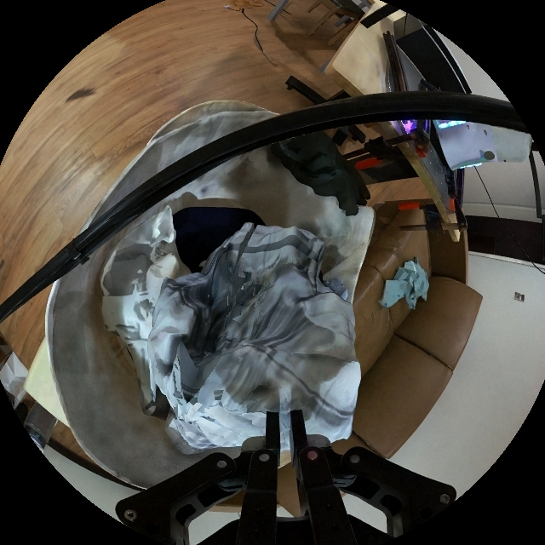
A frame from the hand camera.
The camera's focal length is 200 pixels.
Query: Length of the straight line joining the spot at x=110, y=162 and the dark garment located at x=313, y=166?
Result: 95.5cm
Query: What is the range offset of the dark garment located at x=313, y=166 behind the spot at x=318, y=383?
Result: 15.1cm
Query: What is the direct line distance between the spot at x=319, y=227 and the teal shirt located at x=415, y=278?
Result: 77.4cm
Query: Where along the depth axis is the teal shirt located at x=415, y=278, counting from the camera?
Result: 79.9cm
